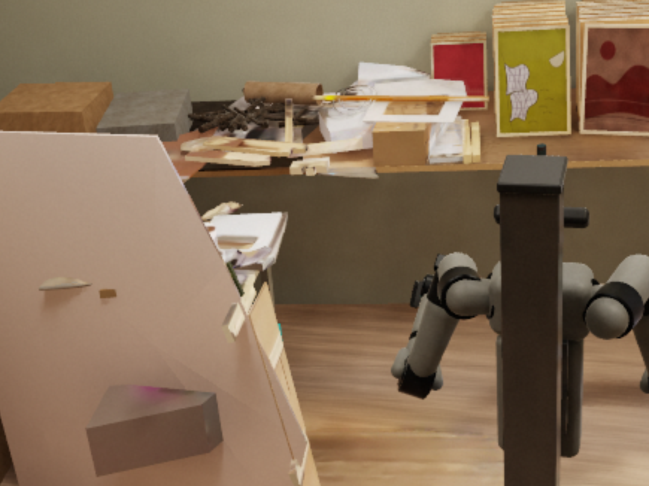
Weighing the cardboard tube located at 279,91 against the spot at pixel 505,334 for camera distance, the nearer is the spot at pixel 505,334.
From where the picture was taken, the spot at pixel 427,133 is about 3.12 m away.
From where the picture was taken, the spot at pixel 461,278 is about 2.26 m away.
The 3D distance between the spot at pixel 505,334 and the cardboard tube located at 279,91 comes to 1.61 m.
